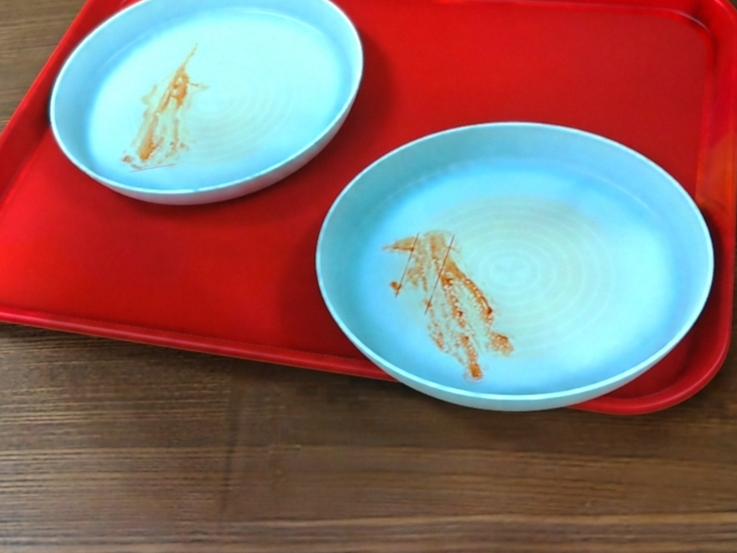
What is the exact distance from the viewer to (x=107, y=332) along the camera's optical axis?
1.629 ft

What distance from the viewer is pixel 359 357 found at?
1.600 feet

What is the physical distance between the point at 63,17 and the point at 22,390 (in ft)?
0.973

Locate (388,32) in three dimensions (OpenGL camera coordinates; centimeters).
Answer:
(1.2, 15.2, -63.1)

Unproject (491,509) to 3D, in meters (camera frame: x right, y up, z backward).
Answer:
(0.052, -0.099, -0.436)

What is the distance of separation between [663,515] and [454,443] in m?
0.093

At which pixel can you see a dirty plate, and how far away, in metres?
(451, 235), 0.514 metres

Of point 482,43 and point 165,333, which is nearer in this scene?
point 165,333

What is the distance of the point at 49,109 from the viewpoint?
620 millimetres

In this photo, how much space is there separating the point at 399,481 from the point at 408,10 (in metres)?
0.322

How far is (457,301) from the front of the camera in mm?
482

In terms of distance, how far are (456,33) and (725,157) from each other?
7.40 inches

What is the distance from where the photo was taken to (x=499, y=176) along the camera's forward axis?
0.542 meters

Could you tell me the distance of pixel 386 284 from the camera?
19.48 inches

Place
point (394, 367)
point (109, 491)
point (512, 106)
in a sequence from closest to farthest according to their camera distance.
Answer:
point (394, 367) → point (109, 491) → point (512, 106)

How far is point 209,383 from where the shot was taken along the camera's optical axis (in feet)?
1.619

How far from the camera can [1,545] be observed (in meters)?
0.455

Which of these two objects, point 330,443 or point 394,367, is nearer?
point 394,367
